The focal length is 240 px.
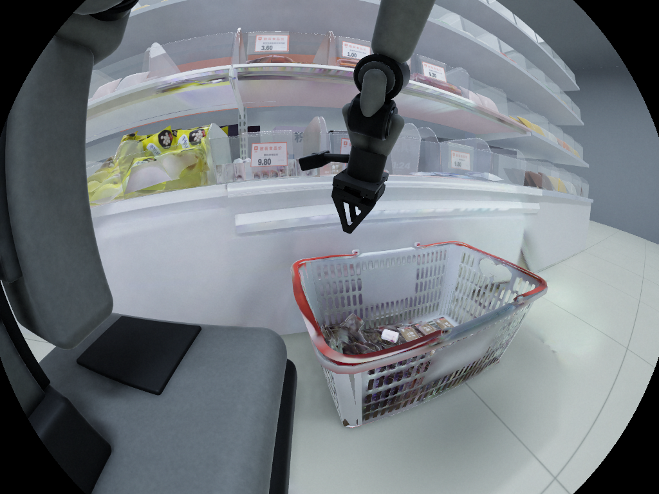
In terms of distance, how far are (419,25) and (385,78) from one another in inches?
3.23

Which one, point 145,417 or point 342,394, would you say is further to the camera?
point 342,394

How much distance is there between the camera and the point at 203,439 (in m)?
0.16

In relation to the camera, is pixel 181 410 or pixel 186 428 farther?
pixel 181 410

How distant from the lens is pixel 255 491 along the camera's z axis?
0.13m

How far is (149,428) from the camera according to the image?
15.0 cm

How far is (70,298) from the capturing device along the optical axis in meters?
0.11

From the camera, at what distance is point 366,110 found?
10.03 inches

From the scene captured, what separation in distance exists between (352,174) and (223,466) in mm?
391

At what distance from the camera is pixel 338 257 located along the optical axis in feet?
1.81

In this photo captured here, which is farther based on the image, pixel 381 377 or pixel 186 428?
pixel 381 377

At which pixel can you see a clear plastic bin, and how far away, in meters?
(129, 160), 0.373 meters

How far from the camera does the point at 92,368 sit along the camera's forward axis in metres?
0.19

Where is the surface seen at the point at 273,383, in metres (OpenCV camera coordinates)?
(-0.072, 0.174, 0.265)

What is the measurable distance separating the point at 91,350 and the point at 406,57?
2.025 ft

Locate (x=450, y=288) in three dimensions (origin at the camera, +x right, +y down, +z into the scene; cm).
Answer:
(35.8, 12.3, 64.2)

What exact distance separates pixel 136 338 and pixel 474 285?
2.480 feet

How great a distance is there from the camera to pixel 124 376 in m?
0.20
